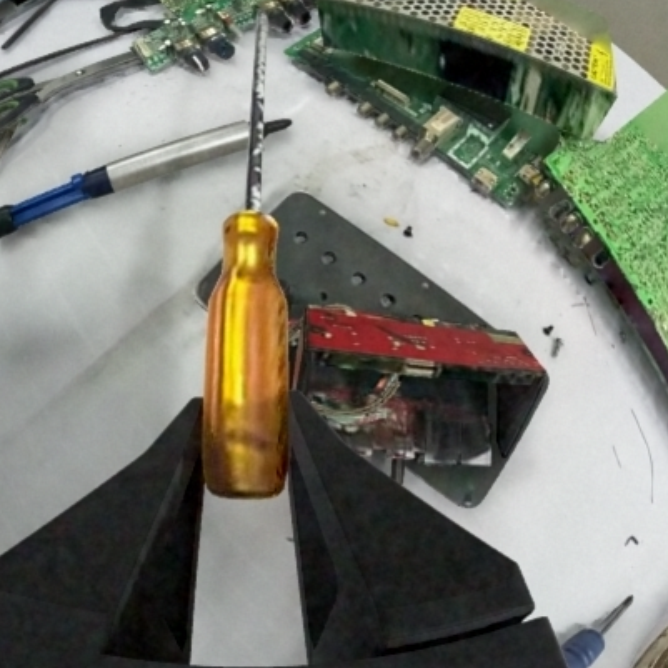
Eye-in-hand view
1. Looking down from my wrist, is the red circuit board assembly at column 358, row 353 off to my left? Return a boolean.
False
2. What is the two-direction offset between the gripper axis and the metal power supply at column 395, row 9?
8.1 cm right, 12.5 cm up.
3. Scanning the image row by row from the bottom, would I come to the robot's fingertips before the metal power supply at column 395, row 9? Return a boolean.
True.
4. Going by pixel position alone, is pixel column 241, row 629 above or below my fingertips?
Below.
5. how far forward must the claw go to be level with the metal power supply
~15.8 cm.
